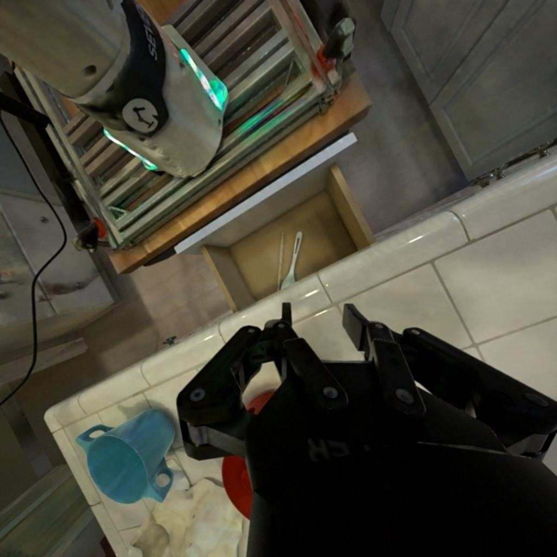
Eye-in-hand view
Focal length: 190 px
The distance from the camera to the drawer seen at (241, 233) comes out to 16.2 inches.
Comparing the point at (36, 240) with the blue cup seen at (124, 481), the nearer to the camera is the blue cup seen at (124, 481).
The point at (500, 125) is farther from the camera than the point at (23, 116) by 11.8 inches.
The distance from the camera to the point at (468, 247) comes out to 7.9 inches.
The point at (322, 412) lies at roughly 2.5 inches from the camera.
